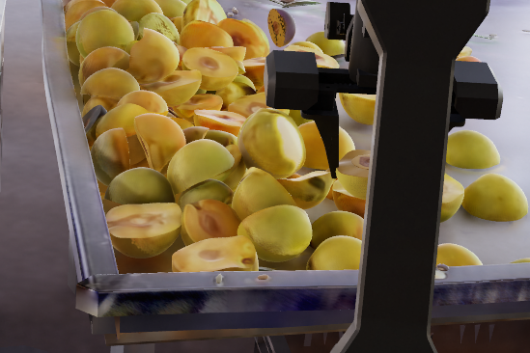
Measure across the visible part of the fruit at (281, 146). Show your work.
Real span ≈ 6.5 cm
Edges: (240, 133), (305, 154)
Span in pixels = √((305 - 240)² + (154 - 133)²) = 68 px
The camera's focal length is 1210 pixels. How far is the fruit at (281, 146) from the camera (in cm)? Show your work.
Distance = focal length × real span / span in pixels = 1210 × 6.5 / 68 = 115.7 cm
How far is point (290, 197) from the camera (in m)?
1.054
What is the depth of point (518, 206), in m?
1.180
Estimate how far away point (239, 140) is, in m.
1.147
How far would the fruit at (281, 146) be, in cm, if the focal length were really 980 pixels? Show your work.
Distance = focal length × real span / span in pixels = 980 × 6.5 / 68 = 93.7 cm
